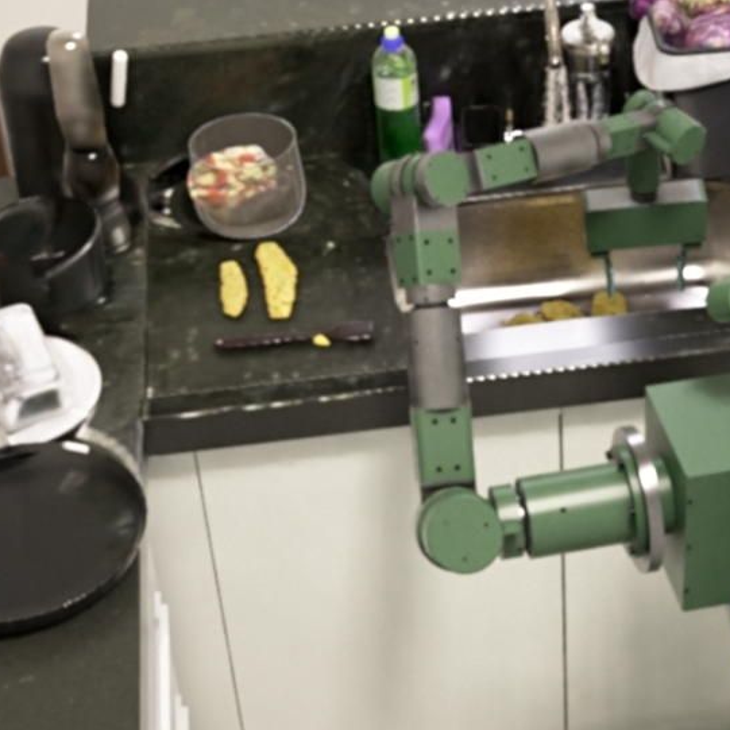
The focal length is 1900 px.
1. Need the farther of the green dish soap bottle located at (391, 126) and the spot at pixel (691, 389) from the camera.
the green dish soap bottle located at (391, 126)
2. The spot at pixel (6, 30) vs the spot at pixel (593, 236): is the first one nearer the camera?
no
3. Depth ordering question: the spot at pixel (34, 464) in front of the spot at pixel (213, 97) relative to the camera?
yes
